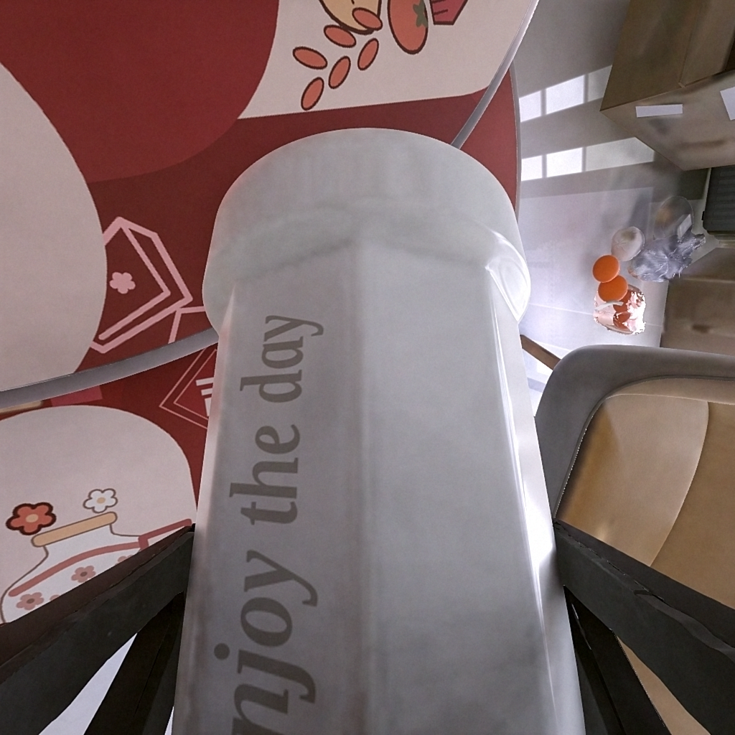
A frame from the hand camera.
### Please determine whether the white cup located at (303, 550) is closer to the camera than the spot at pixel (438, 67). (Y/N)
Y

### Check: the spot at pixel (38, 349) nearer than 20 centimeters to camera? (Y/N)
Y

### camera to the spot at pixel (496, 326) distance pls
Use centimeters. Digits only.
7.4

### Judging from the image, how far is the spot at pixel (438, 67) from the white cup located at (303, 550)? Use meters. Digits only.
0.212

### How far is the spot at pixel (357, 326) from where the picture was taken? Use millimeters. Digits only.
64

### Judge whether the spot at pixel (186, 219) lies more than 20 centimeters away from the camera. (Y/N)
N

